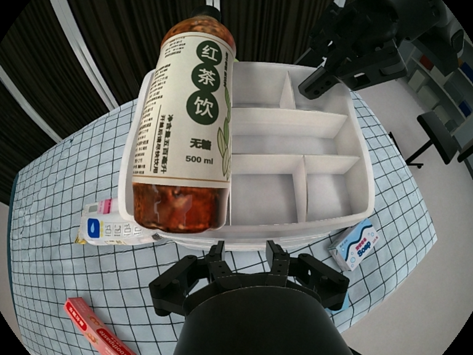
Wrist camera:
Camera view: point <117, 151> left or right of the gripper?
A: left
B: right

A

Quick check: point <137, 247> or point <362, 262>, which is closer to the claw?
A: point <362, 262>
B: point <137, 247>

B

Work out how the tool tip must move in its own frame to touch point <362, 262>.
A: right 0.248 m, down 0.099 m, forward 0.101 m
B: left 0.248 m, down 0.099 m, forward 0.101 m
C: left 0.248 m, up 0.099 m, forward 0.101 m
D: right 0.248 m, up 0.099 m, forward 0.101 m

A

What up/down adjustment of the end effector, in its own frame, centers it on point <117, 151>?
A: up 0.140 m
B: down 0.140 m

A

